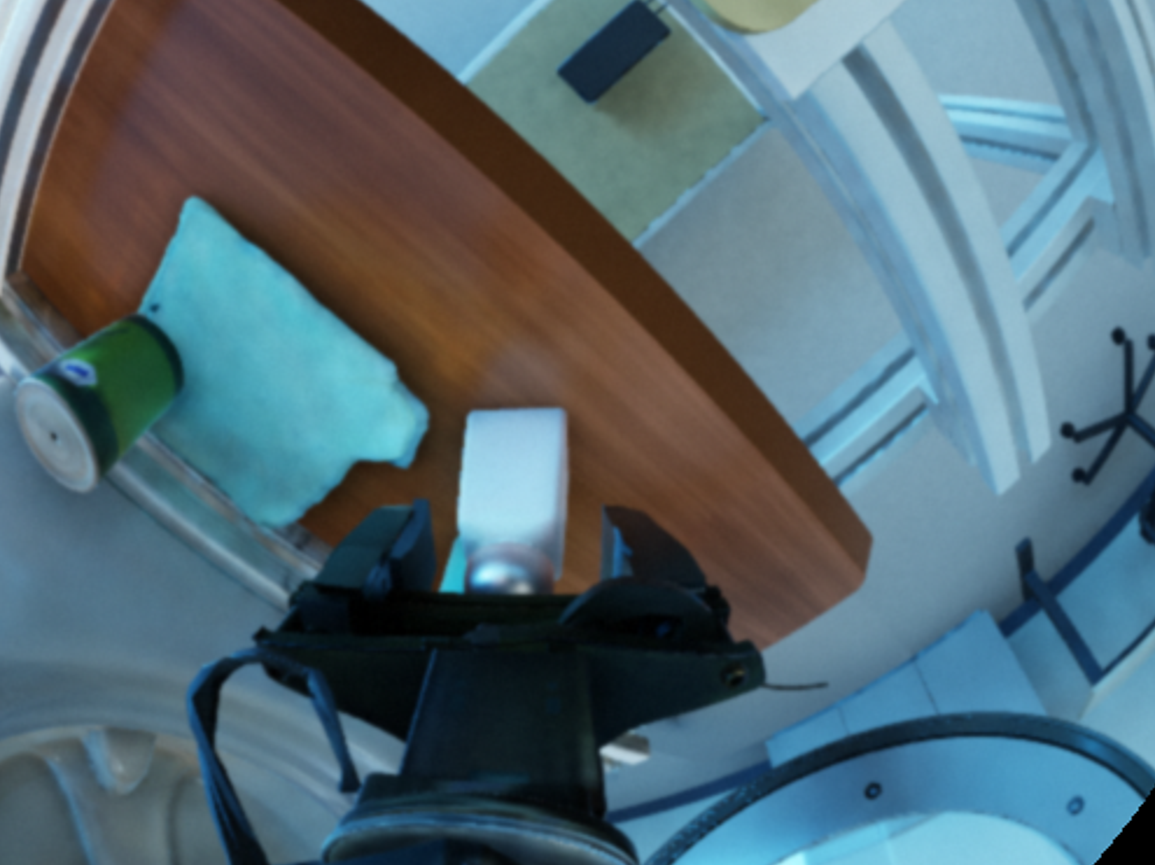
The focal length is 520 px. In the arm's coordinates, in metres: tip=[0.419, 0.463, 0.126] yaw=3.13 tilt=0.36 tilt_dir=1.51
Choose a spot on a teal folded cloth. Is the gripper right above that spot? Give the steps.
Teal folded cloth: pixel (295, 420)
Spot straight below the gripper: (525, 444)
Error right in the picture ~ -0.086 m
Error up in the picture ~ 0.014 m
Picture right, in the arm's axes = (cos(yaw), sin(yaw)) = (cos(3.13), sin(3.13)) = (-1.000, 0.012)
Picture up, in the arm's axes = (-sin(yaw), cos(yaw)) = (-0.012, -1.000)
Move = error right * picture right + error up * picture up = -0.086 * (-1.000, 0.012) + 0.014 * (-0.012, -1.000) = (0.086, -0.015) m
Goal = tip + move = (0.419, 0.463) + (0.086, -0.015) = (0.505, 0.448) m
Length of the move = sqrt(0.086**2 + (-0.015)**2) = 0.087 m
Lined up (within 0.02 m)? 0.087 >= 0.02, so no
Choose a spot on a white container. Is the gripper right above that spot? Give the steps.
White container: pixel (502, 462)
Spot straight below the gripper: (525, 444)
Error right in the picture ~ -0.005 m
Error up in the picture ~ 0.014 m (measured in the arm's xy plane; from this camera angle, the point appears below the landing spot)
Picture right, in the arm's axes = (cos(yaw), sin(yaw)) = (cos(3.13), sin(3.13)) = (-1.000, 0.012)
Picture up, in the arm's axes = (-sin(yaw), cos(yaw)) = (-0.012, -1.000)
Move = error right * picture right + error up * picture up = -0.005 * (-1.000, 0.012) + 0.014 * (-0.012, -1.000) = (0.005, -0.014) m
Goal = tip + move = (0.419, 0.463) + (0.005, -0.014) = (0.424, 0.449) m
Length of the move = sqrt(0.005**2 + (-0.014)**2) = 0.015 m
Lined up (within 0.02 m)? 0.015 < 0.02, so yes
